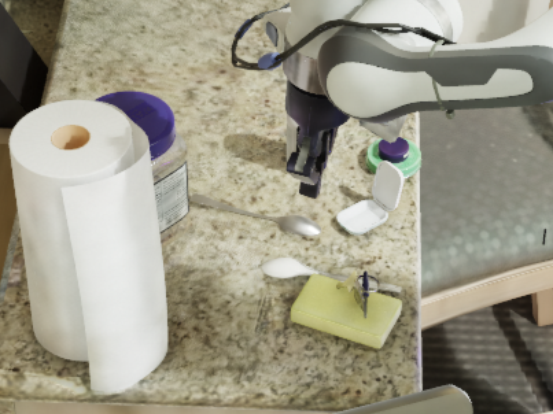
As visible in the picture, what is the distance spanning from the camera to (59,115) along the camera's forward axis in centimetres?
206.6

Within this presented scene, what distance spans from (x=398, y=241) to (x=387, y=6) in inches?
20.66

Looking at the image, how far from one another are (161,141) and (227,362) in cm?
26.8

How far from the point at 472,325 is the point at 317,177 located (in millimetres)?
1556

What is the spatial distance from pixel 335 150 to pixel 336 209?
0.378 ft

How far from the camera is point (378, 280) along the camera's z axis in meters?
2.278

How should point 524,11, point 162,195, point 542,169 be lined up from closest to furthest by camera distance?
point 162,195
point 542,169
point 524,11

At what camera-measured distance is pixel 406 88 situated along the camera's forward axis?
71.41 inches

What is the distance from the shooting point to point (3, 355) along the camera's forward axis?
2.186 metres

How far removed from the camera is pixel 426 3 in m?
1.876

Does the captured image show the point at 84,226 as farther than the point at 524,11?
No

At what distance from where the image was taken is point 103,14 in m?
2.687

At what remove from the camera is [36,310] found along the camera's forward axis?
7.090ft

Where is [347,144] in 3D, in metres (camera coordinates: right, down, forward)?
(0.093, -0.081, 2.468)

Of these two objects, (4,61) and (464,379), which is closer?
(4,61)

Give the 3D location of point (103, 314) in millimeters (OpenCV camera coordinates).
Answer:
(-190, 118, 2080)

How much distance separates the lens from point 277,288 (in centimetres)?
226.8
